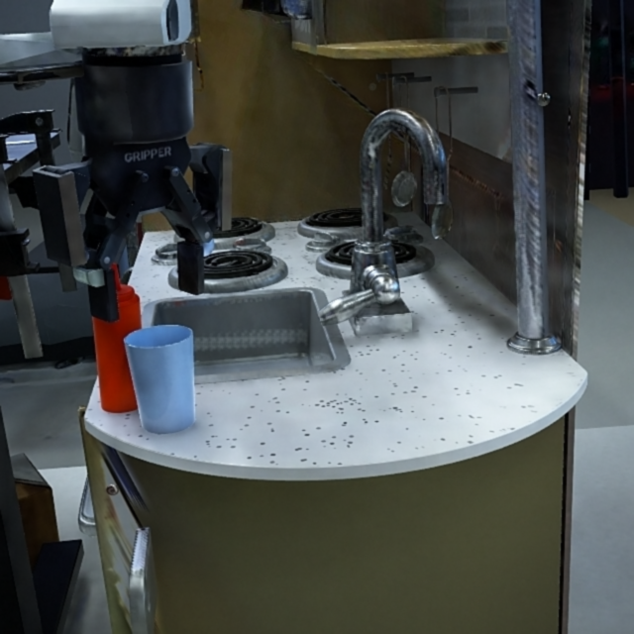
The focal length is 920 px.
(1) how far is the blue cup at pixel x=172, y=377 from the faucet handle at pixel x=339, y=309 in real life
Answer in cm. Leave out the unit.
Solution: 21.1
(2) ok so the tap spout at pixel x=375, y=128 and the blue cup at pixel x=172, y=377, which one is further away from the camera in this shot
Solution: tap spout
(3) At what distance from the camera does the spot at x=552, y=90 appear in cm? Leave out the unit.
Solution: 73.6
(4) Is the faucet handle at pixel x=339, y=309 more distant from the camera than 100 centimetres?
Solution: no
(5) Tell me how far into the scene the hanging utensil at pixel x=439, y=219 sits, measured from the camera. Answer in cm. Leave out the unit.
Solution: 90.2
